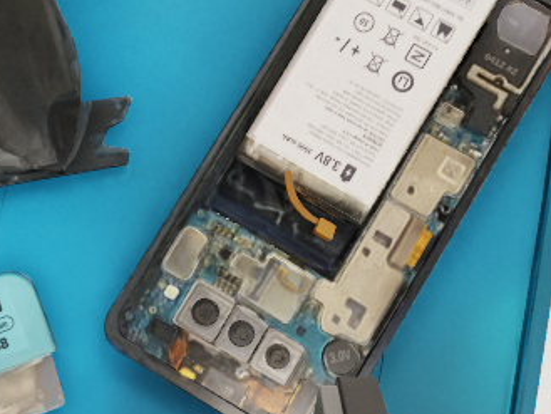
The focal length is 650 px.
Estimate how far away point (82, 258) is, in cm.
19.0
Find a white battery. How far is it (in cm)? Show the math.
Position in the image: (357, 56)
Opposite edges: (303, 40), (426, 115)
Size in the image = √((426 - 303)² + (115 - 40)²) = 144 px
Physical size ≈ 4.0 cm
Distance = focal length × physical size / size in the image = 650 × 4.0 / 144 = 18.1 cm
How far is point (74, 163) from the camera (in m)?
0.189
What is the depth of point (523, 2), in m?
0.184
